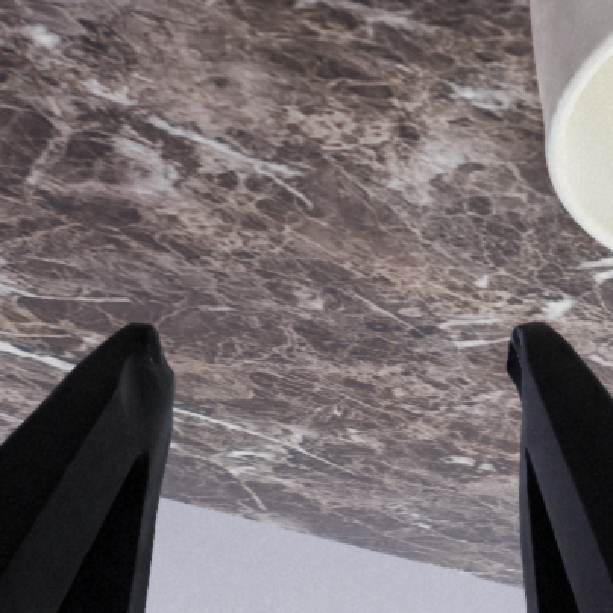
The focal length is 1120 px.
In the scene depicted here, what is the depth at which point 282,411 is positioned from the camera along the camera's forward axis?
0.514 metres

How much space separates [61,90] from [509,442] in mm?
281

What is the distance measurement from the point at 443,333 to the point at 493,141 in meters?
0.125

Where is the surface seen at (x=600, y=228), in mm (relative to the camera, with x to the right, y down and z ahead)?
(50, -13, 190)

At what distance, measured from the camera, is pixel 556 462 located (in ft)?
0.298

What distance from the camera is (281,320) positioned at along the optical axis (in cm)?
43.2

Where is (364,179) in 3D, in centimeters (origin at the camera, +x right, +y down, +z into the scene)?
(1.8, -3.8, 33.8)

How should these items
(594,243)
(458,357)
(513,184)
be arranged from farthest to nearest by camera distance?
1. (458,357)
2. (594,243)
3. (513,184)

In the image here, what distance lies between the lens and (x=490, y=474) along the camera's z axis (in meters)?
0.553

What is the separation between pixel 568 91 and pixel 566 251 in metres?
0.207

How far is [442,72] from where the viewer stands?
288 mm

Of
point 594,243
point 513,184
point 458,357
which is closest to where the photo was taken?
point 513,184

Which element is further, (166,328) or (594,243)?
(166,328)

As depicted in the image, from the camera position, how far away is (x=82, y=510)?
0.094m

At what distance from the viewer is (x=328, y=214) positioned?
1.177ft

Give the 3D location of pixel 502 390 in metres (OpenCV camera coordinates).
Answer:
(0.081, 0.035, 0.464)

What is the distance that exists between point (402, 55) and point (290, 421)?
0.876ft

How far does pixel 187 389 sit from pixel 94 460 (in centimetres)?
40.9

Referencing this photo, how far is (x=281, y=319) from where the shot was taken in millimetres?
430

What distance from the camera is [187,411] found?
0.528 m

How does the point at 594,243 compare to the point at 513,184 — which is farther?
the point at 594,243

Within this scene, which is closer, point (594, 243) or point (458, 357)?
point (594, 243)

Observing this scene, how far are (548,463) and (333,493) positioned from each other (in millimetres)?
522
